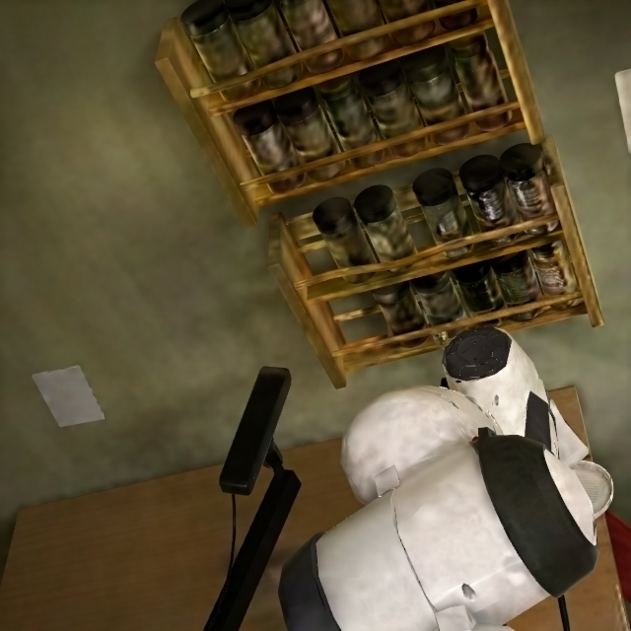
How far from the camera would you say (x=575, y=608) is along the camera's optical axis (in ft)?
4.477

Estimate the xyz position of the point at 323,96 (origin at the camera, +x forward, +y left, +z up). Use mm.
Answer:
(1243, -9, 240)

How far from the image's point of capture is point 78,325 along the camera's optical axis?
1.564 metres

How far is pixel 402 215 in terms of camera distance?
1.422 metres

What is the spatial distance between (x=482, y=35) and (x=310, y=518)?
0.736m

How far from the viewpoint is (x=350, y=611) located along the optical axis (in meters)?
0.722

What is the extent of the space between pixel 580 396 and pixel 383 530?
0.976m

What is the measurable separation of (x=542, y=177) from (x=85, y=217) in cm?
56.7

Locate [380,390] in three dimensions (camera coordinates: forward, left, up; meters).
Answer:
(1.642, -0.093, -0.109)

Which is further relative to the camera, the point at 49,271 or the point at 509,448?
the point at 49,271

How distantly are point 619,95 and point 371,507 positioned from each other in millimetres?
723

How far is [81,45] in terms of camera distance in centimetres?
126.7

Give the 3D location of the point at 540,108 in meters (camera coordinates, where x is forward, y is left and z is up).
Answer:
(1.312, -0.260, 0.238)

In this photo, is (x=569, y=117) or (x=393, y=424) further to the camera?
(x=569, y=117)

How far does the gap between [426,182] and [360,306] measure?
0.850ft

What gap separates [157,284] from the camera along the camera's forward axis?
4.950ft

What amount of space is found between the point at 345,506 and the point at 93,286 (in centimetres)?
46.5

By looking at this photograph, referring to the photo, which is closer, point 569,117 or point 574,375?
point 569,117

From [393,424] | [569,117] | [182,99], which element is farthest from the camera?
[569,117]

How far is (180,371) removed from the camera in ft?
5.319

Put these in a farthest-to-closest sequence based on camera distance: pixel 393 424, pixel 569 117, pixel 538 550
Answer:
pixel 569 117 → pixel 393 424 → pixel 538 550

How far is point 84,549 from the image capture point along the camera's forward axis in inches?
67.62

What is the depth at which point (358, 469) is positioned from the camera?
31.88 inches
